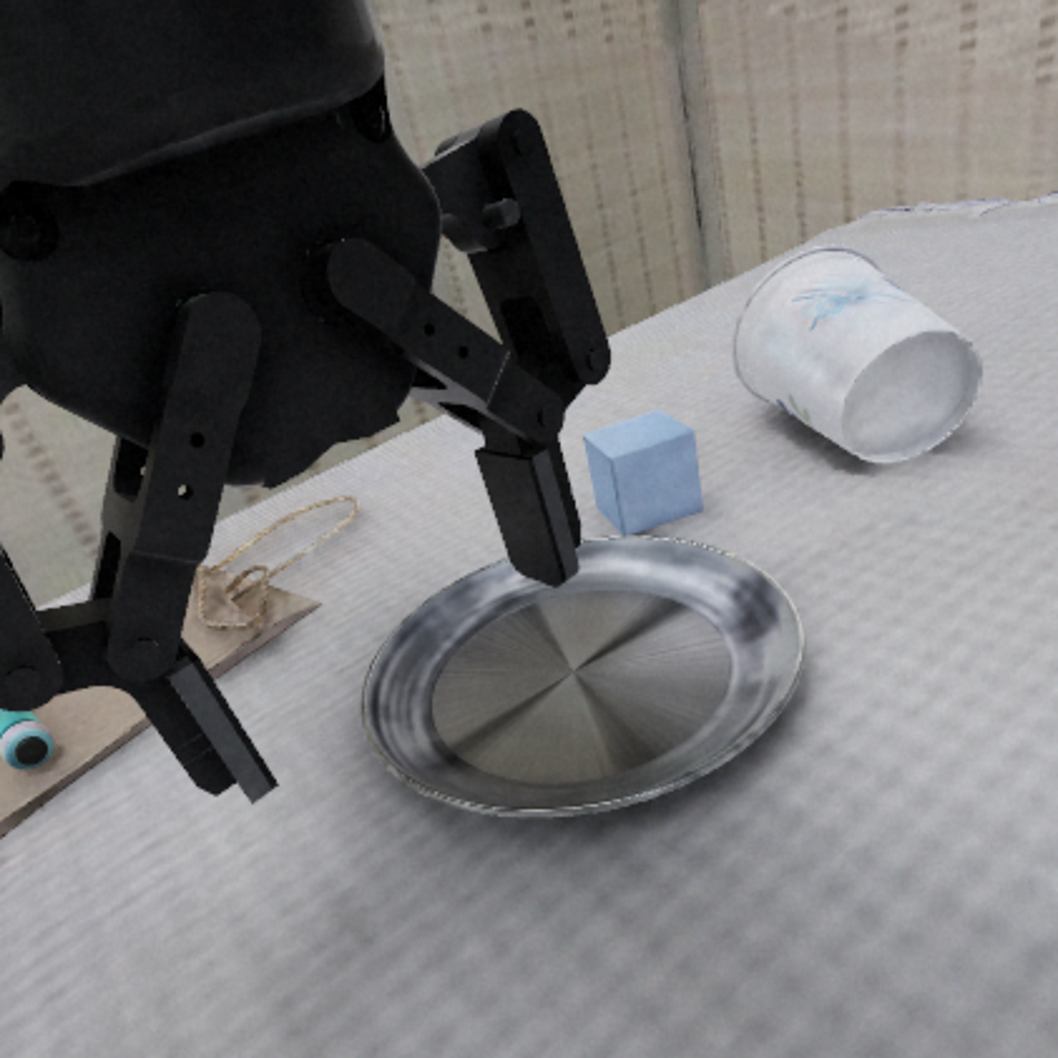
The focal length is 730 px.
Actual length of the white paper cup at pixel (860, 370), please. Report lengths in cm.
around 10.6 cm
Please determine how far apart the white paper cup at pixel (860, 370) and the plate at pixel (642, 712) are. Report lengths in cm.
around 16.3 cm
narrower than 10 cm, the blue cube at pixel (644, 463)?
yes
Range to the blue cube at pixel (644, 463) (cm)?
around 28.8 cm
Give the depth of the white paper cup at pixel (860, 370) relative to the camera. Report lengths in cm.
around 27.1 cm
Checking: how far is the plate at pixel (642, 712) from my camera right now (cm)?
around 21.2 cm
